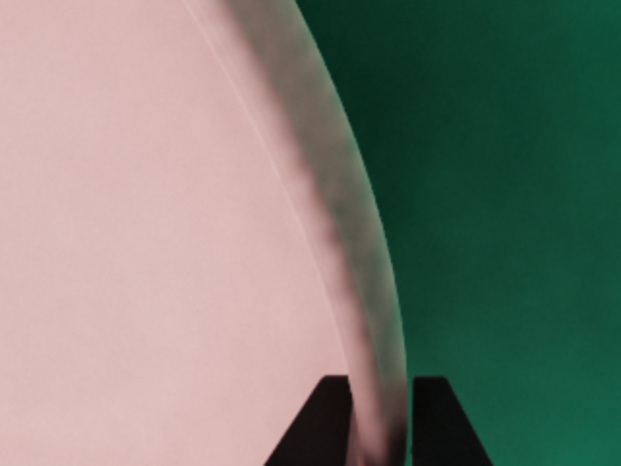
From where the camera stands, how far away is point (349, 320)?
0.081 m

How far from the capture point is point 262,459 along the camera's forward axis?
0.145m

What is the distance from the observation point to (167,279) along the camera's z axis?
137 millimetres

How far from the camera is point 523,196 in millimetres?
141

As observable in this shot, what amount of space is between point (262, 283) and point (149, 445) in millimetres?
53

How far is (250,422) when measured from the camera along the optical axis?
0.144 m

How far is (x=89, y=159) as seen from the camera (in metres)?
0.130

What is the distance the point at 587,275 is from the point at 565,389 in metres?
0.026

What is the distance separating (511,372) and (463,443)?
78 mm

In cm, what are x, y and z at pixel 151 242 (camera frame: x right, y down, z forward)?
(-2.1, 0.1, 13.4)

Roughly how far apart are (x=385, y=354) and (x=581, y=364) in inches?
3.05

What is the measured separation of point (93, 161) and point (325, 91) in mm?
58

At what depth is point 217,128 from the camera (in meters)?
0.113

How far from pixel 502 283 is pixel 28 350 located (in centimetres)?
8.0

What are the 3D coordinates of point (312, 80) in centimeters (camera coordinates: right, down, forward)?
(0.0, -1.2, 7.8)

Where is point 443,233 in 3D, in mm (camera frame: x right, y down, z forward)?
(22, 0, 154)

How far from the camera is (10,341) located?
16.8 centimetres

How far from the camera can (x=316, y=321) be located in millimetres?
120
